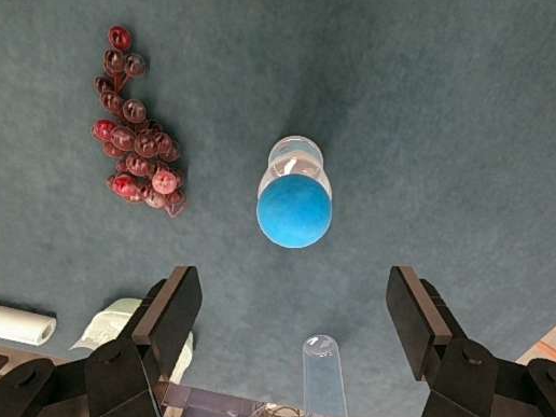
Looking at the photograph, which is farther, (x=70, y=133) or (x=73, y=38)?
(x=70, y=133)

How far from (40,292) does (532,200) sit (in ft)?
2.12

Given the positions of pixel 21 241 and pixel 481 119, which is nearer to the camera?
pixel 481 119

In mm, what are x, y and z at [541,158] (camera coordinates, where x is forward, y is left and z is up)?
(280, -290, 54)

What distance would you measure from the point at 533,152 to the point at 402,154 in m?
0.14

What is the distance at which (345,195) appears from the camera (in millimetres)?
313

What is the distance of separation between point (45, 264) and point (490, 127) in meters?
0.56

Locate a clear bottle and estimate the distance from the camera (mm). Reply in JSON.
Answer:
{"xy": [331, 405], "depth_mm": 318}

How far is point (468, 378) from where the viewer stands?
0.06 m

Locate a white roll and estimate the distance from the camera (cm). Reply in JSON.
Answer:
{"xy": [11, 318], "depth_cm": 39.5}

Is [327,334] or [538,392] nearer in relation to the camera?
[538,392]

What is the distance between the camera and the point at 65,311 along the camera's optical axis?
41.7cm

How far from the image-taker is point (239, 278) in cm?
37.4

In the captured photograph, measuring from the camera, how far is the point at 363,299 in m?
0.38

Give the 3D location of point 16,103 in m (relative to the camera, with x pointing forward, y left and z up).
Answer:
(0.295, 0.252, 0.101)

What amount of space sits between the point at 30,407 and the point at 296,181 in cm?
13.9

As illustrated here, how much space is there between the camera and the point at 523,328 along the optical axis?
38.6 cm

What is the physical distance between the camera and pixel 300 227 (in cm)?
16.5

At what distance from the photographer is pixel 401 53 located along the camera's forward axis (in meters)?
0.25
